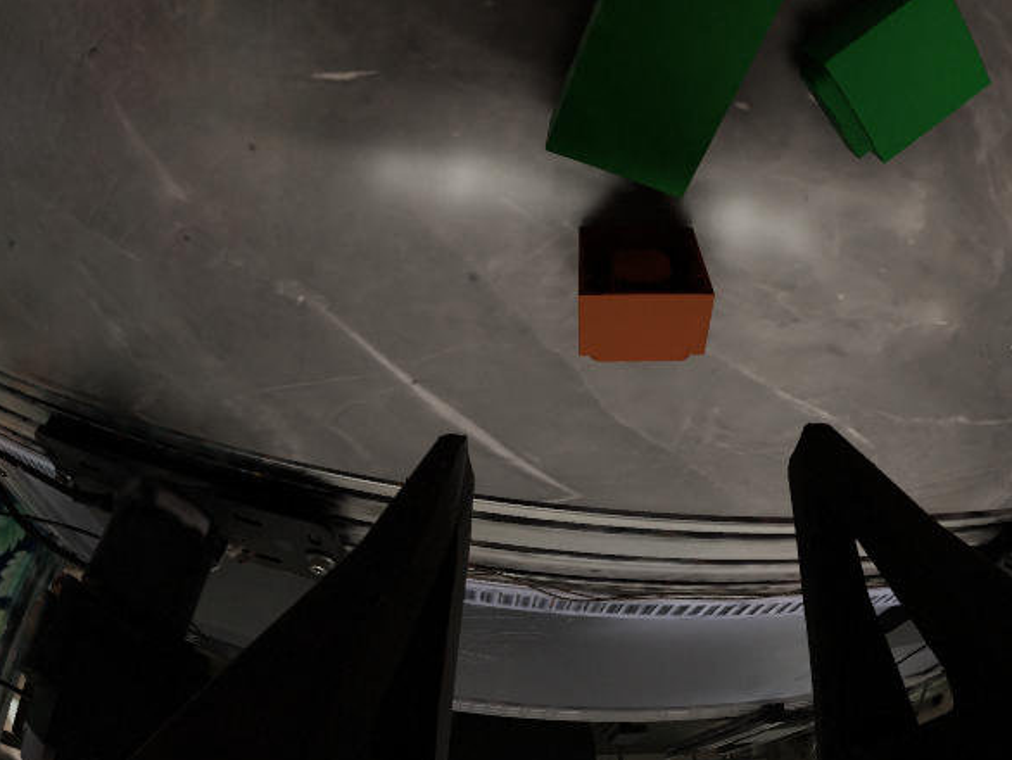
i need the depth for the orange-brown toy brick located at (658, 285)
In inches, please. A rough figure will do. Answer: 5
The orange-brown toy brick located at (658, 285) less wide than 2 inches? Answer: yes
